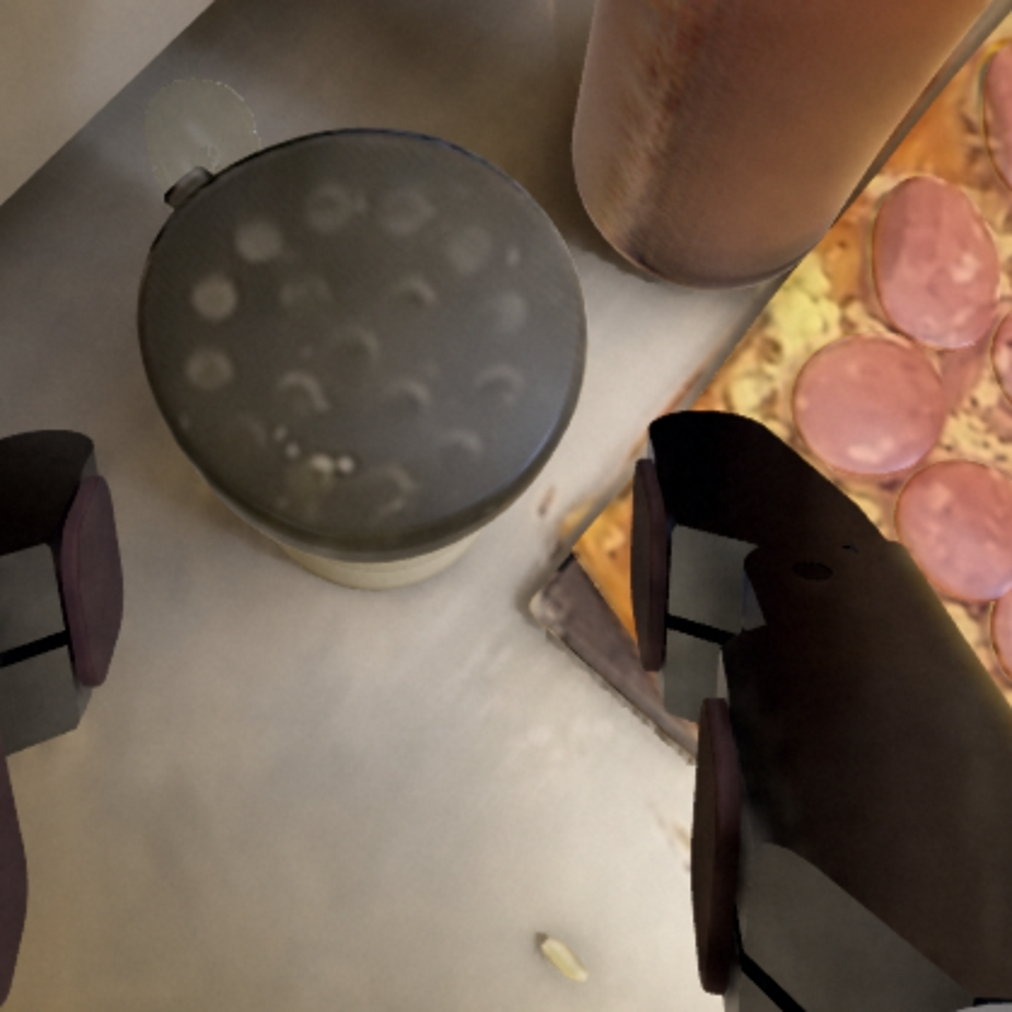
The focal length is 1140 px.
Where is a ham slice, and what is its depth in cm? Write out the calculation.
Location: (877, 423)
Edges: (789, 404), (943, 404)
Span in pixels = 943 − 789 = 154 px
Physical span ≈ 3.7 cm
Depth = focal length × physical span ÷ span in pixels = 1140 × 3.7 ÷ 154 = 27.4 cm
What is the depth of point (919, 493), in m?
0.273
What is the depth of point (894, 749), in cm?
11.6
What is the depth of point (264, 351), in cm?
19.5
